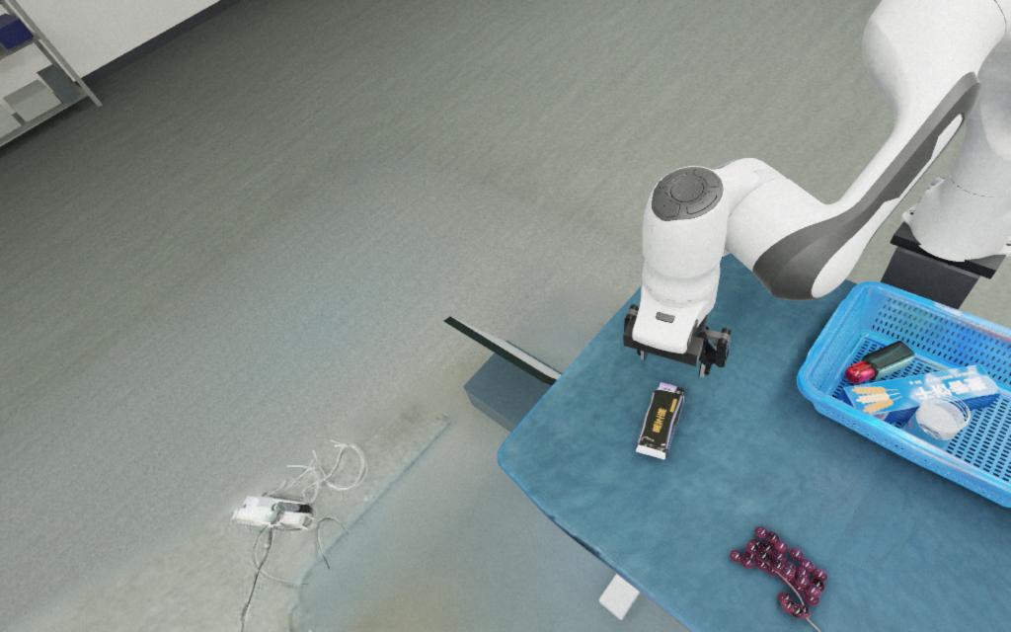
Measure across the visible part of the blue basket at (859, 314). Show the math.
Real span ~ 25.0 cm
Opposite edges: (897, 454), (966, 313)
Apparent span = sqrt((966 - 897)**2 + (454 - 313)**2) = 157 px
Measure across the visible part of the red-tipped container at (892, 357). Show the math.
Real span ~ 7.2 cm
Opposite edges: (872, 366), (911, 349)
Apparent span = sqrt((911 - 872)**2 + (366 - 349)**2) = 43 px
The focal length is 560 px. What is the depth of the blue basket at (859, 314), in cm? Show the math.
Depth = focal length * real span / apparent span = 560 * 25.0 / 157 = 89.2 cm
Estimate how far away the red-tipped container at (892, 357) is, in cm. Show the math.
Depth = focal length * real span / apparent span = 560 * 7.2 / 43 = 93.8 cm
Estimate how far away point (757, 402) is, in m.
0.959
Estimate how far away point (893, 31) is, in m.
0.535
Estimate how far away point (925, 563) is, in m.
0.767
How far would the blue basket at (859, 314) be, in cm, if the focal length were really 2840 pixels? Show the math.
Depth = focal length * real span / apparent span = 2840 * 25.0 / 157 = 452.2 cm
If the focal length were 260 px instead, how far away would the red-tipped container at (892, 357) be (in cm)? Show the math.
Depth = focal length * real span / apparent span = 260 * 7.2 / 43 = 43.5 cm
